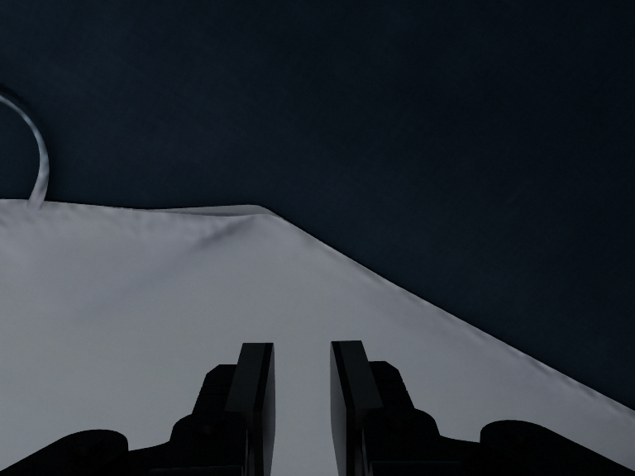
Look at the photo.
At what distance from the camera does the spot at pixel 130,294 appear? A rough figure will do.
27 centimeters

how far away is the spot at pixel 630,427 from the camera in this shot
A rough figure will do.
32 centimeters

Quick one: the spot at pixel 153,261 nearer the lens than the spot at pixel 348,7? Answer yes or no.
no

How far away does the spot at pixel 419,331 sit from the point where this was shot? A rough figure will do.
29 centimeters

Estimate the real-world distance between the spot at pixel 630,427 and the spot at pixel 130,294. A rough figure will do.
23 centimeters

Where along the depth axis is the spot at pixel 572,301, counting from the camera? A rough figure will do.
29 centimeters

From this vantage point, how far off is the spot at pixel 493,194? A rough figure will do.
26 centimeters

